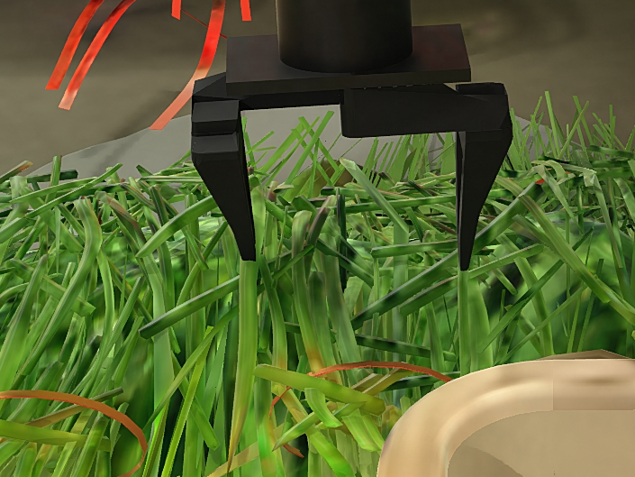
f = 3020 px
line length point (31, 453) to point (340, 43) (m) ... 0.21
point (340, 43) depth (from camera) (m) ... 1.26
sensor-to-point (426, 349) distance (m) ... 1.32
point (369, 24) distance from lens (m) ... 1.25
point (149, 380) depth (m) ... 1.32
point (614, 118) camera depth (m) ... 1.82
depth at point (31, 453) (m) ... 1.23
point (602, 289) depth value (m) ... 1.26
